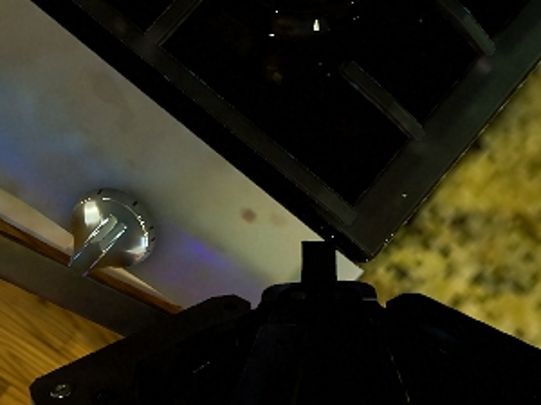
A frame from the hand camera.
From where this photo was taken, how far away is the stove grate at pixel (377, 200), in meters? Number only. 0.332
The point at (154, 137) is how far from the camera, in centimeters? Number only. 32.0
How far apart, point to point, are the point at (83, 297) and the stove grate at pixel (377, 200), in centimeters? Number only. 97.0
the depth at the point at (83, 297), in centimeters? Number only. 118.6
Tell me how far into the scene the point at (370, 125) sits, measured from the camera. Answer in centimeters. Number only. 36.2
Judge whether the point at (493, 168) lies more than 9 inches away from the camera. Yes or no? Yes
